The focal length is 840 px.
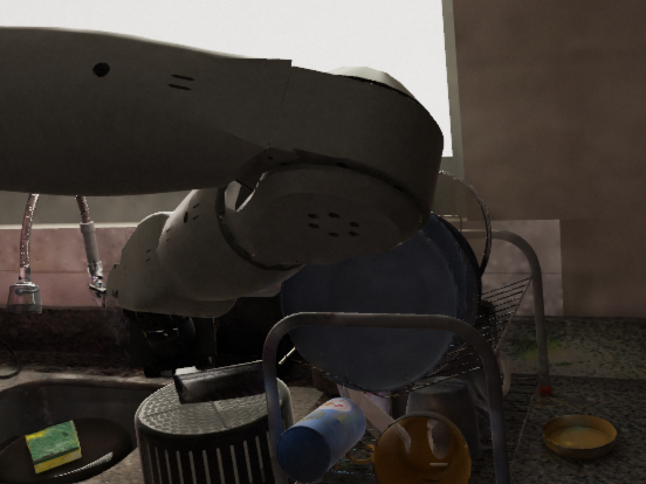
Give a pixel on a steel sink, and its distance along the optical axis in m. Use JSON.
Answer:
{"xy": [137, 385], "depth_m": 1.454}

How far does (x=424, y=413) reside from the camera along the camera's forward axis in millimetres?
941

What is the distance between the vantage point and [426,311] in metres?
0.97

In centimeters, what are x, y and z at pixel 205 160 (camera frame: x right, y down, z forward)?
(-7.1, -4.9, 50.5)

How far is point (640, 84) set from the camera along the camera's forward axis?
1155mm

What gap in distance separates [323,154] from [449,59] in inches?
32.75

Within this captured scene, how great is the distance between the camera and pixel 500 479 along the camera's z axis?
89.5cm

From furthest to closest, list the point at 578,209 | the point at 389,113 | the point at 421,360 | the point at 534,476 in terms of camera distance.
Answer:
the point at 578,209
the point at 534,476
the point at 421,360
the point at 389,113

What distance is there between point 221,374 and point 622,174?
633mm

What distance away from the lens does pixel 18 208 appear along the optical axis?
1659 mm

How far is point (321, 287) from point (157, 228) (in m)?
0.28

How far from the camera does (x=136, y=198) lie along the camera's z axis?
1553 millimetres

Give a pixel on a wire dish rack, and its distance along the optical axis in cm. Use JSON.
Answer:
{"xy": [272, 405], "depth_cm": 97.4}

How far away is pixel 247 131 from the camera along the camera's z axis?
49.2 centimetres

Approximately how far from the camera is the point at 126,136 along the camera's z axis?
50.7 cm

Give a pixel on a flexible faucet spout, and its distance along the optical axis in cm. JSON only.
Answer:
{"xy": [28, 296], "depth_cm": 130.0}

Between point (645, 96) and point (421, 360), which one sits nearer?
point (421, 360)

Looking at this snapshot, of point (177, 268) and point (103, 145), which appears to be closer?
point (103, 145)

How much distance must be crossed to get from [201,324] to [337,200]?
1.851 ft

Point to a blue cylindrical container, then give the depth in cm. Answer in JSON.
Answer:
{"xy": [309, 456], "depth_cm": 94.0}

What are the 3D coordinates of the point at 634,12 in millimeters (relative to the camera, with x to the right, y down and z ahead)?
(426, -315, 1133)
